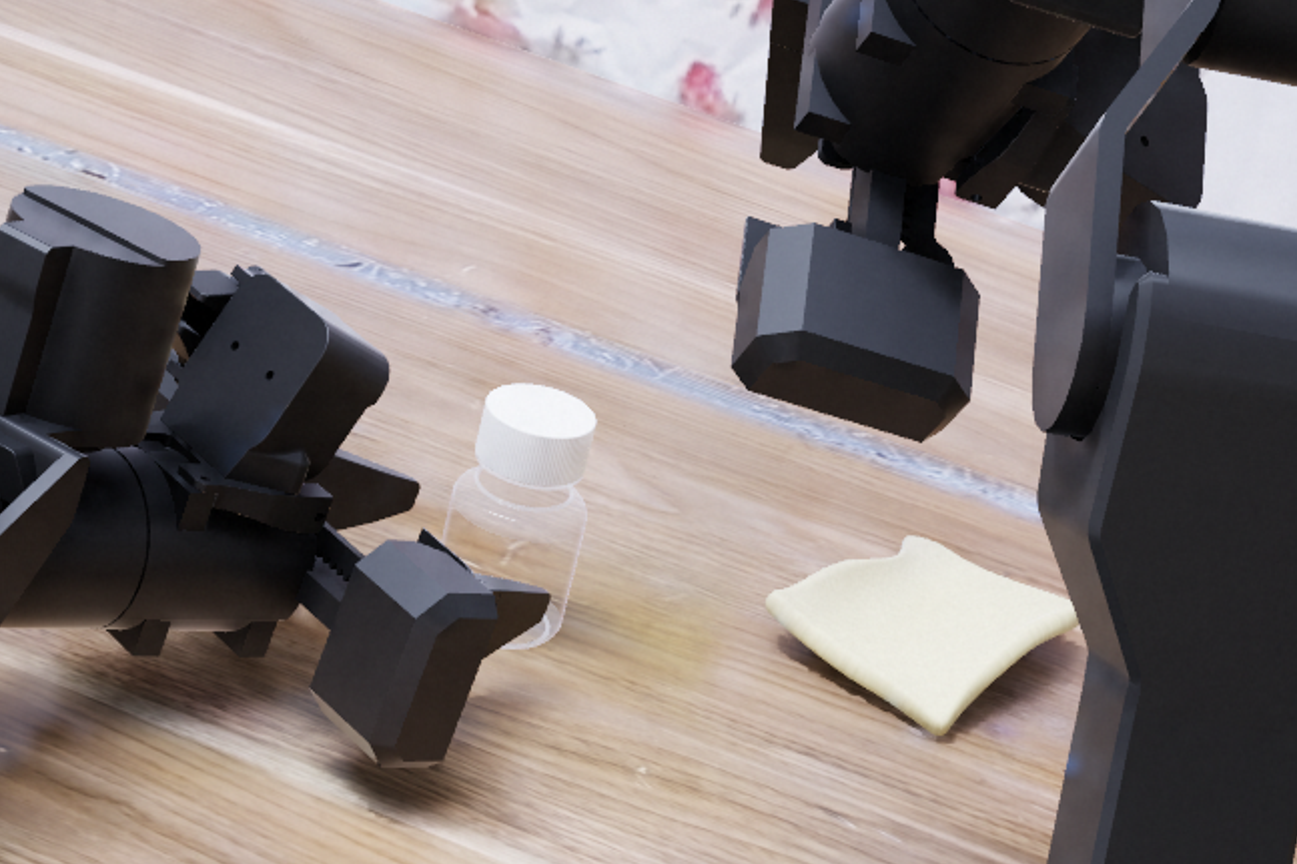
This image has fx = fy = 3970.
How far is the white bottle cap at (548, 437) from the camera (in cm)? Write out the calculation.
Physical size ≈ 3.7 cm
Endpoints: (481, 422), (591, 448)
Size in pixels = √((591 - 481)² + (448 - 422)²) = 113 px
Depth = focal length × physical size / size in pixels = 3970 × 3.7 / 113 = 130.0 cm
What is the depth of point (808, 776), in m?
1.302
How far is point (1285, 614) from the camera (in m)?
0.735
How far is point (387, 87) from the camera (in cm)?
173.4
